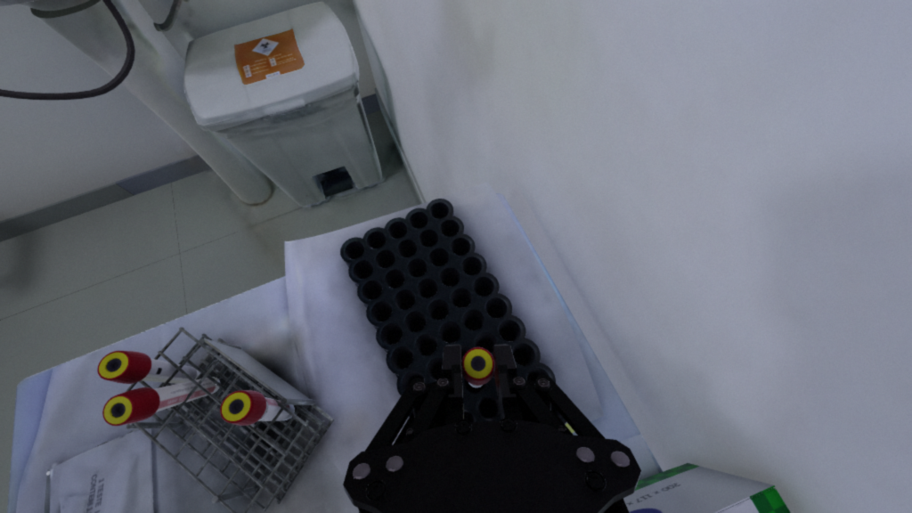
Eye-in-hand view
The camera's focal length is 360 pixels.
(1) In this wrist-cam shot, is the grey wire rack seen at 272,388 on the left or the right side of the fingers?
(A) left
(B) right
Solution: A
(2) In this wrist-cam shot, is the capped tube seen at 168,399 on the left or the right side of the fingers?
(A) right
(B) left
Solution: B
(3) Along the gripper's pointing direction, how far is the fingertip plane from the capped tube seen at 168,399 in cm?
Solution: 0.9 centimeters
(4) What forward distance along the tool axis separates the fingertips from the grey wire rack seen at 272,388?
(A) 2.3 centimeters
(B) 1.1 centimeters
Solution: A
